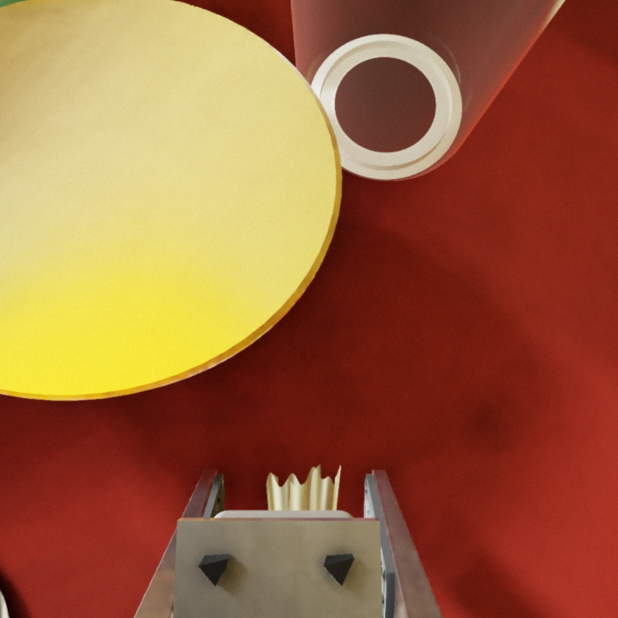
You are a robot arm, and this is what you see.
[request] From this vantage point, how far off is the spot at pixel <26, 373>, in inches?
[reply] Close to 5.5in.
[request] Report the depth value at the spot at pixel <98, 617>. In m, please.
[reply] Around 0.195m.
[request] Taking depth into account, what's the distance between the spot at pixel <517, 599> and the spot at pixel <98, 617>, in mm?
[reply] Approximately 149mm.
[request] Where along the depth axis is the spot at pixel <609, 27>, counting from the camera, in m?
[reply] That's 0.222m.
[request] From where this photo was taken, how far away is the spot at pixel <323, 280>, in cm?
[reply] Around 20.9cm.
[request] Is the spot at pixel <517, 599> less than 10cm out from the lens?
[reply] no
